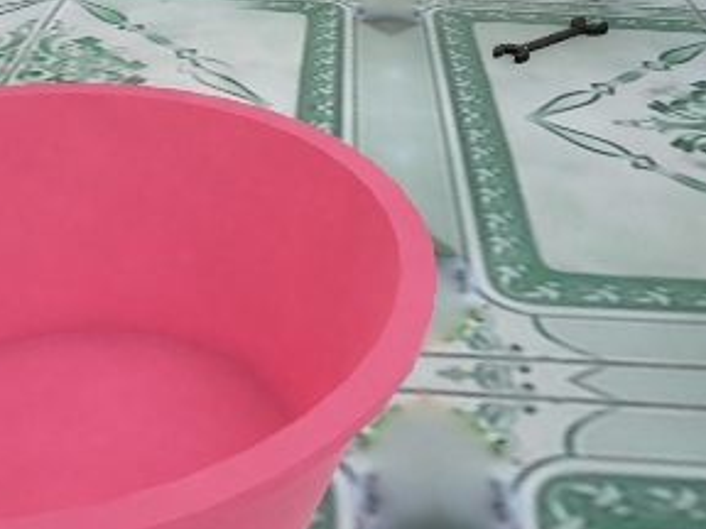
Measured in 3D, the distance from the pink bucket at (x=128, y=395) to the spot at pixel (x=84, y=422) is 2.5cm.
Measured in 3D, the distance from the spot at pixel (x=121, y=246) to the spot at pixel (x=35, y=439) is 10.2cm.
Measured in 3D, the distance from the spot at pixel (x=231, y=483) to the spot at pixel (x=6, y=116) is 25.5cm.
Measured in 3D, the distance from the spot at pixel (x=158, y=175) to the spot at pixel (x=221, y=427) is 12.0cm.
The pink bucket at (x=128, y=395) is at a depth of 42.3cm.
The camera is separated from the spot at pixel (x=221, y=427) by 41.0cm.
